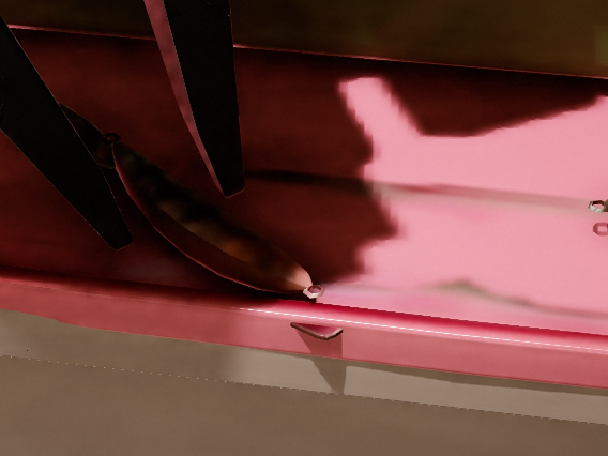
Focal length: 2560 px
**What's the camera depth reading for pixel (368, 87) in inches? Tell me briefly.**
It's 20.1 in away.

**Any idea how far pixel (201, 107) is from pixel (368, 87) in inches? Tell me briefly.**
Estimated: 2.6 in.

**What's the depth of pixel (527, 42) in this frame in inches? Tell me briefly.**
Roughly 19.7 in.

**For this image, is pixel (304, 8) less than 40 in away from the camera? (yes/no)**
Yes.

